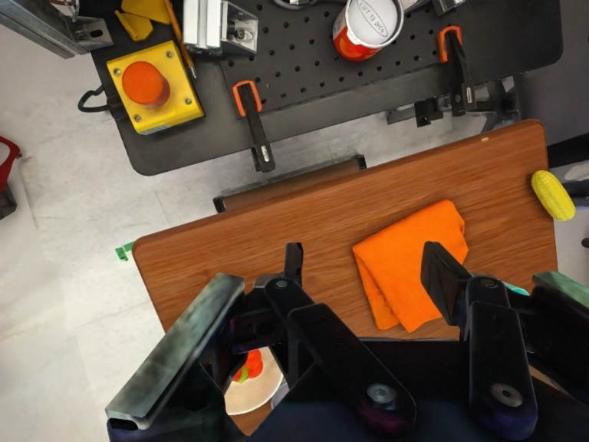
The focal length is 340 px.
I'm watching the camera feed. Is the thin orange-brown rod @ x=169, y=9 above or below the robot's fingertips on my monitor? above
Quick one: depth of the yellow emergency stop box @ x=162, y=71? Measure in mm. 359
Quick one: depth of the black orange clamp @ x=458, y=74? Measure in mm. 431
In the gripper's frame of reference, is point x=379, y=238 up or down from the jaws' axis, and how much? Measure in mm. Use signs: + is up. -106
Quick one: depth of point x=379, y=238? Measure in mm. 475
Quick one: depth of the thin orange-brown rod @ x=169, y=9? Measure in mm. 387
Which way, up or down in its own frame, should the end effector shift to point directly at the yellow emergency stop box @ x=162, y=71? up
